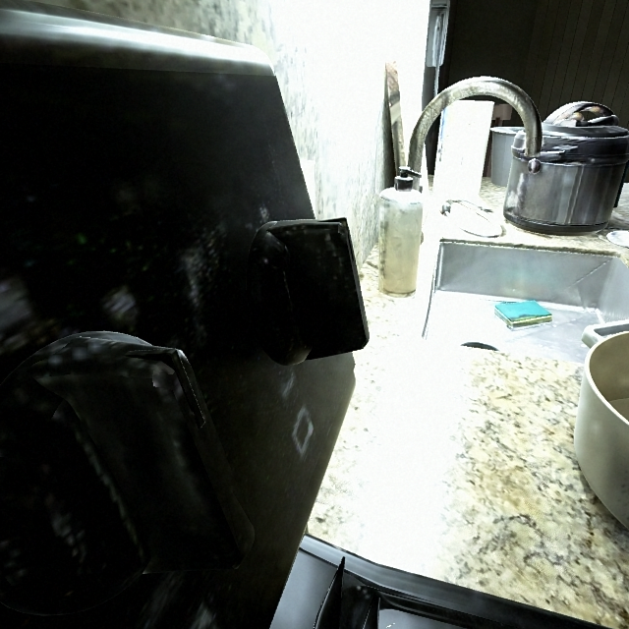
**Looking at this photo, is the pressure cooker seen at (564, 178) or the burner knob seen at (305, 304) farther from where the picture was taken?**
the pressure cooker

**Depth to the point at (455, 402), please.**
51.9 cm

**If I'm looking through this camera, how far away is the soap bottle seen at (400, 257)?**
73.4 cm

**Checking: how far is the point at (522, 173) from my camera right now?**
107.5 cm

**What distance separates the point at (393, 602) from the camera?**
26.2 cm

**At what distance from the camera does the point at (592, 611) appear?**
31.2 cm

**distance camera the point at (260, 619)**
12.1 cm

